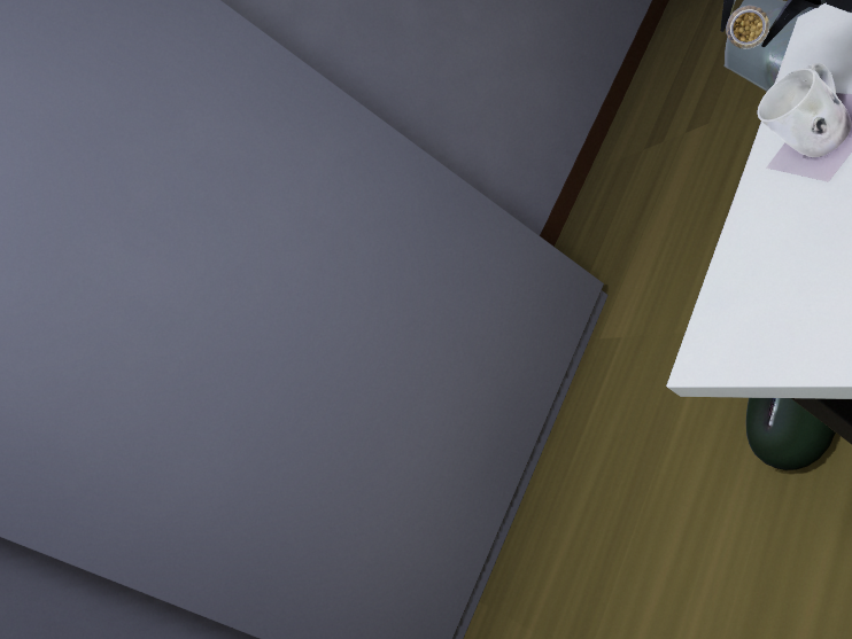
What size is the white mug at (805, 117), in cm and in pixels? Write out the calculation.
Real size ≈ 10.6 cm
Endpoints: (784, 75), (824, 154)
Apparent size = √((824 - 784)² + (154 - 75)²) = 89 px
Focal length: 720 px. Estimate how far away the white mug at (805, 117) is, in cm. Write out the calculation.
Depth = focal length · real size / apparent size = 720 · 10.6 / 89 = 85.8 cm
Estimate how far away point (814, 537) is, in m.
1.415
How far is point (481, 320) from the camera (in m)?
2.268
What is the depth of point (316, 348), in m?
2.000
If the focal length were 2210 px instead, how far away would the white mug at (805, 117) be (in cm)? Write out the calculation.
Depth = focal length · real size / apparent size = 2210 · 10.6 / 89 = 263.2 cm
